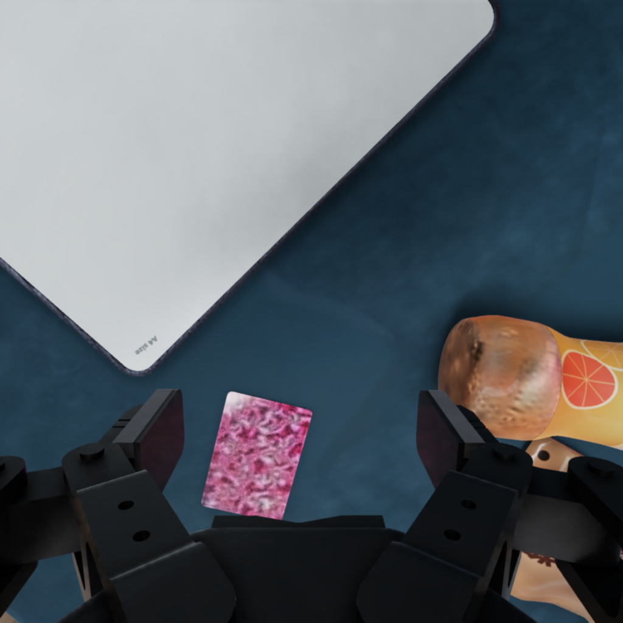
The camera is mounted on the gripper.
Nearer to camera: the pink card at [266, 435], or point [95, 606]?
point [95, 606]

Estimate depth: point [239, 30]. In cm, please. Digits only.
24

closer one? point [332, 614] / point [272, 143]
point [332, 614]

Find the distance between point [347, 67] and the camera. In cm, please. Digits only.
25

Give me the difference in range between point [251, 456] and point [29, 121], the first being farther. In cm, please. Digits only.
5

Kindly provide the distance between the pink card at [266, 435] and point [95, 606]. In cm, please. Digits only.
24

